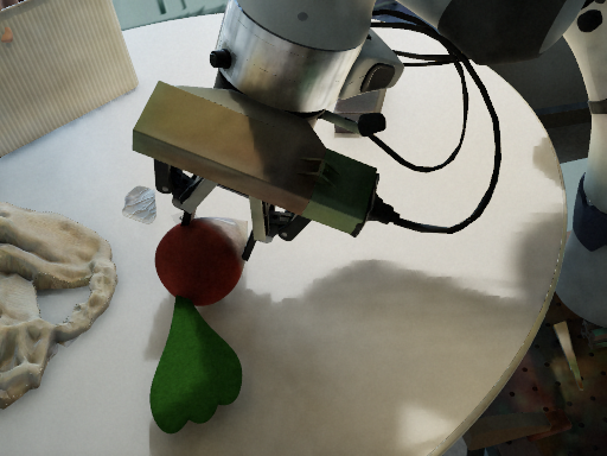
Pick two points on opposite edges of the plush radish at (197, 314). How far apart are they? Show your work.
Physical size ≈ 16.8 cm
Edges: (193, 422), (202, 217)
Size in the image = sqrt((202 - 193)^2 + (422 - 217)^2) = 205 px
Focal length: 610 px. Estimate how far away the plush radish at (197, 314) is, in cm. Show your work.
Distance = focal length * physical size / size in the image = 610 * 16.8 / 205 = 50.0 cm
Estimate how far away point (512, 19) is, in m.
0.343
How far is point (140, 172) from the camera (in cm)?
72.2
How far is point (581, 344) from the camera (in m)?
0.686
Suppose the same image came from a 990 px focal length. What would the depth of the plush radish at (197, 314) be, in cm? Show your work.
Distance = focal length * physical size / size in the image = 990 * 16.8 / 205 = 81.1 cm
